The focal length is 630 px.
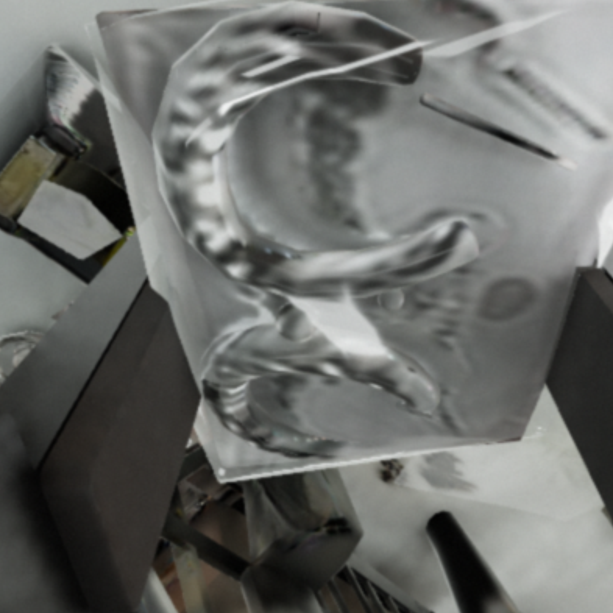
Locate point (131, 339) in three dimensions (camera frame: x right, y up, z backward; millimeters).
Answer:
(-14, -3, -53)

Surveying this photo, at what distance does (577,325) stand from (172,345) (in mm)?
38

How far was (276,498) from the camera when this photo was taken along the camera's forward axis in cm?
17.9

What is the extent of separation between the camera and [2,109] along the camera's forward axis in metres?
0.205

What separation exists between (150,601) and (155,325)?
0.162 feet

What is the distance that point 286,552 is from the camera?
16.7 cm

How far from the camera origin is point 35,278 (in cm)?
25.3

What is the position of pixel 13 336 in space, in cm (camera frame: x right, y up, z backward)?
(-11.1, -1.2, -25.1)

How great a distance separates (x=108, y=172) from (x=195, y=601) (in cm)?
12.5

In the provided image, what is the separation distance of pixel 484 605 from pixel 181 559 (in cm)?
21.5

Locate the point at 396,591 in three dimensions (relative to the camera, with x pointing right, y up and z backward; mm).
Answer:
(43, -137, -293)

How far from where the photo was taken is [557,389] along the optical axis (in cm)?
6.3

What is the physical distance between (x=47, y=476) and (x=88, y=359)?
0.039 feet

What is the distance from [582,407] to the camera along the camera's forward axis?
0.185 feet

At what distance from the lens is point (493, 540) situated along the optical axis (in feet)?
1.317

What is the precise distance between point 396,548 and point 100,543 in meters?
0.370

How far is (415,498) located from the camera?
364 millimetres

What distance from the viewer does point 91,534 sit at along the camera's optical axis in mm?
42
